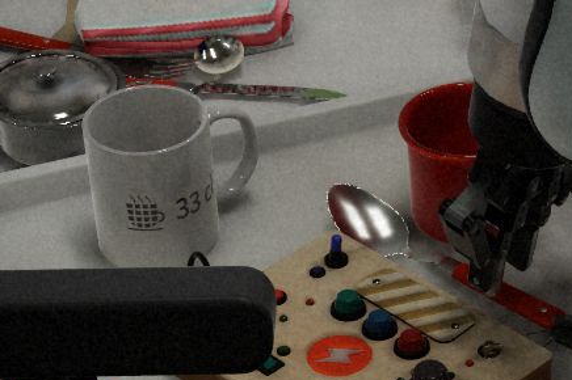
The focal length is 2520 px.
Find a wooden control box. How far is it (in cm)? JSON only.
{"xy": [411, 363], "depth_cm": 151.7}
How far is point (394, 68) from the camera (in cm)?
184.1
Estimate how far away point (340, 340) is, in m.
1.54
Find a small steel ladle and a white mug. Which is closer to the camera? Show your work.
Small steel ladle: at (213, 53), depth ≈ 184.8 cm
White mug: at (131, 207), depth ≈ 161.4 cm
Comparison: 161.4 < 184.8
Closer to the camera: white mug
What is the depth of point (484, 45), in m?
1.43
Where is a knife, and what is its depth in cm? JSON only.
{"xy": [210, 87], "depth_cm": 182.0}
